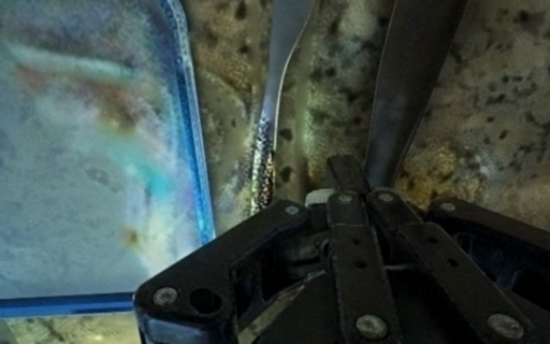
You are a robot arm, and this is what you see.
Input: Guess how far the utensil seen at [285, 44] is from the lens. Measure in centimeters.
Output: Approximately 16.2 cm.
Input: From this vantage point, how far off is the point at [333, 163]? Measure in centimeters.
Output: Approximately 15.8 cm.
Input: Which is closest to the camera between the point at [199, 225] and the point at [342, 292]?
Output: The point at [342, 292].
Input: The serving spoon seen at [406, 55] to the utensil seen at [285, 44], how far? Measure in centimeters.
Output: Approximately 4.9 cm.
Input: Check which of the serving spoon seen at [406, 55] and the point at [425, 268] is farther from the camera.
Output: The serving spoon seen at [406, 55].
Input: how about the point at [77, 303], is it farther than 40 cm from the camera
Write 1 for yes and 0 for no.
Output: 0
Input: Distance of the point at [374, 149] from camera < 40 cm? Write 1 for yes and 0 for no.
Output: 1
